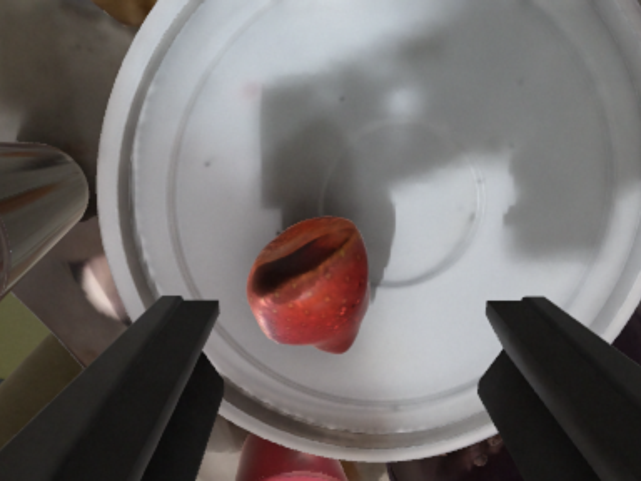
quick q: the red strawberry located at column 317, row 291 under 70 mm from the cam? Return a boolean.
false

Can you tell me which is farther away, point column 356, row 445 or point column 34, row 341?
point column 34, row 341

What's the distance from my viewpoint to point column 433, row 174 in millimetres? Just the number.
159

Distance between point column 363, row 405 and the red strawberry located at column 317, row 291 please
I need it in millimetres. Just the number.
68

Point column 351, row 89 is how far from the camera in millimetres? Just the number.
146

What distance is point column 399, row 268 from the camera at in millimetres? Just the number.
166

